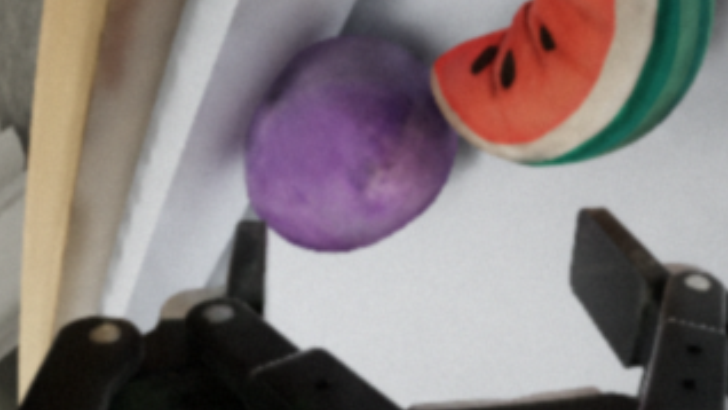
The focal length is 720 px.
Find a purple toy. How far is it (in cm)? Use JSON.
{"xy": [326, 138], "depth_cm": 21.7}
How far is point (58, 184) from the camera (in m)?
0.20
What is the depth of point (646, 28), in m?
0.15
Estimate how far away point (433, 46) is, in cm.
24.8
